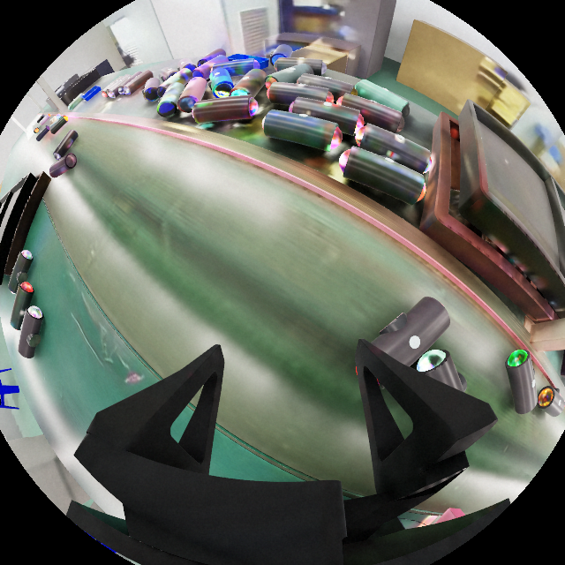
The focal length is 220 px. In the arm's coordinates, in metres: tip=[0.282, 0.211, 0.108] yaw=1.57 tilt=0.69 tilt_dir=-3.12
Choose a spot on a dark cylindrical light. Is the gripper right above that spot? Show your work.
Dark cylindrical light: at (423, 327)
Spot straight below the gripper: (290, 343)
Error right in the picture ≈ 0.123 m
Error up in the picture ≈ 0.007 m
Picture right, in the arm's axes = (cos(yaw), sin(yaw)) = (cos(1.57), sin(1.57)) = (0.001, 1.000)
Picture up, in the arm's axes = (-sin(yaw), cos(yaw)) = (-1.000, 0.001)
Move = error right * picture right + error up * picture up = 0.123 * (0.001, 1.000) + 0.007 * (-1.000, 0.001) = (-0.007, 0.123) m
Target = tip + move = (0.282, 0.211) + (-0.007, 0.123) = (0.275, 0.334) m
Length of the move = sqrt((-0.007)^2 + 0.123^2) = 0.123 m
Lined up (within 0.02 m)? 0.123 >= 0.02, so no
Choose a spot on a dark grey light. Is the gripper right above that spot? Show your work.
Dark grey light: at (390, 182)
Spot straight below the gripper: (290, 343)
Error right in the picture ≈ 0.121 m
Error up in the picture ≈ 0.171 m
Picture right, in the arm's axes = (cos(yaw), sin(yaw)) = (cos(1.57), sin(1.57)) = (0.001, 1.000)
Picture up, in the arm's axes = (-sin(yaw), cos(yaw)) = (-1.000, 0.001)
Move = error right * picture right + error up * picture up = 0.121 * (0.001, 1.000) + 0.171 * (-1.000, 0.001) = (-0.171, 0.121) m
Target = tip + move = (0.282, 0.211) + (-0.171, 0.121) = (0.111, 0.332) m
Length of the move = sqrt((-0.171)^2 + 0.121^2) = 0.209 m
Lined up (within 0.02 m)? 0.209 >= 0.02, so no
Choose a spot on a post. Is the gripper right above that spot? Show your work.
Post: at (527, 320)
Spot straight below the gripper: (290, 343)
Error right in the picture ≈ 0.391 m
Error up in the picture ≈ -0.013 m, ignoring height (the point only appears above the landing spot because of the viewpoint)
Picture right, in the arm's axes = (cos(yaw), sin(yaw)) = (cos(1.57), sin(1.57)) = (0.001, 1.000)
Picture up, in the arm's axes = (-sin(yaw), cos(yaw)) = (-1.000, 0.001)
Move = error right * picture right + error up * picture up = 0.391 * (0.001, 1.000) + (-0.013) * (-1.000, 0.001) = (0.013, 0.391) m
Target = tip + move = (0.282, 0.211) + (0.013, 0.391) = (0.295, 0.602) m
Length of the move = sqrt(0.013^2 + 0.391^2) = 0.391 m
Lined up (within 0.02 m)? 0.391 >= 0.02, so no
